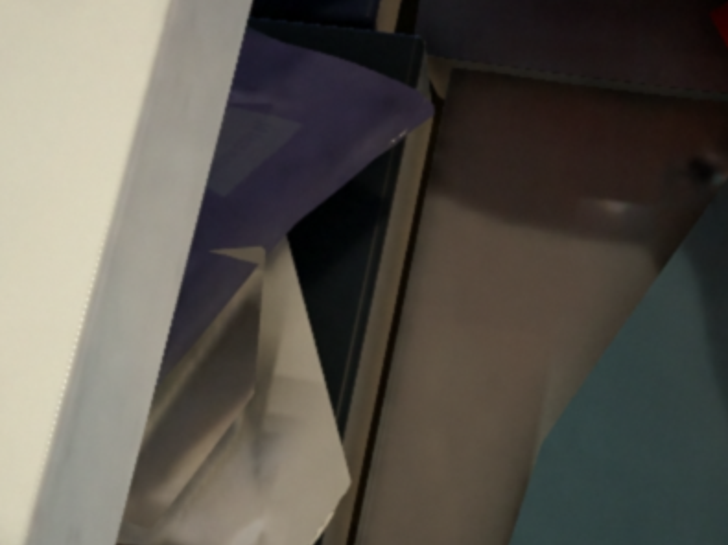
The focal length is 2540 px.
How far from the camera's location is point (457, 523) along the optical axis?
46.8 centimetres

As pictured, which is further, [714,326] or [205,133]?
[714,326]

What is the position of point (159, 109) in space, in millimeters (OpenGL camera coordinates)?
(-25, 20, -313)

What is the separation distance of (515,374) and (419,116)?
0.05 meters

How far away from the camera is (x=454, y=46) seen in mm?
512

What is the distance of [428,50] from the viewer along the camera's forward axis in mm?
513

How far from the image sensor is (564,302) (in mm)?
488

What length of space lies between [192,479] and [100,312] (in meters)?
0.14

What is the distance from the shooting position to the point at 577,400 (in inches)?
18.37

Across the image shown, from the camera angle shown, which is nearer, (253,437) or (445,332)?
(253,437)

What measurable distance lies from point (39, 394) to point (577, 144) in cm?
23.4

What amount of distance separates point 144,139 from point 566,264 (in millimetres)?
196

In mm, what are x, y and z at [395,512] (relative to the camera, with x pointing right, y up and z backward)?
(6, -45, -470)

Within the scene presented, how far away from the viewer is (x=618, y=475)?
0.46m

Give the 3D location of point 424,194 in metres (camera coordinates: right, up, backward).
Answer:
(0.013, 0.016, -0.522)

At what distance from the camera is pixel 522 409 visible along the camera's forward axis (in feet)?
1.57

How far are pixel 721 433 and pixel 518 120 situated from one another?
3.42 inches

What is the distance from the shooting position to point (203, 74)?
334mm

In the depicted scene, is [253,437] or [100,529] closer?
[100,529]

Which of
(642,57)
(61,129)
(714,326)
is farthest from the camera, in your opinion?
(642,57)

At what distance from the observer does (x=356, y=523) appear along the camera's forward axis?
0.49 m

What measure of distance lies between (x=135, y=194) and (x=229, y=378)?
0.430 feet

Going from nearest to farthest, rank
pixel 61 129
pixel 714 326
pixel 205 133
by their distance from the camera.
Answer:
pixel 61 129
pixel 205 133
pixel 714 326
